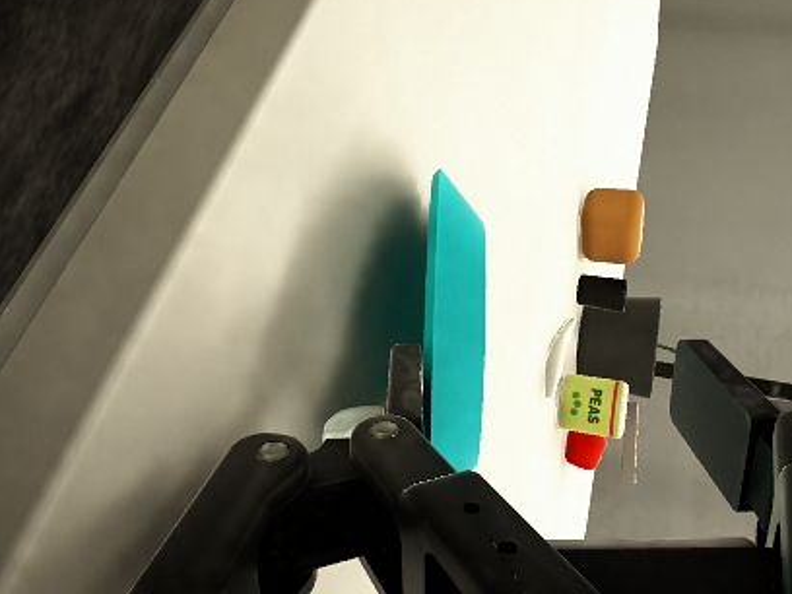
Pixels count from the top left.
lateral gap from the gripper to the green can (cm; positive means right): +11.6
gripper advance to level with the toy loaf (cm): 40.0
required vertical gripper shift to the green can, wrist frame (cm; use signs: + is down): +19.1
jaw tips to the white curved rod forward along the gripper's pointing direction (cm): 29.4
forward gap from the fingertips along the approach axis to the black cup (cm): 40.7
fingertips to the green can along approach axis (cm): 34.2
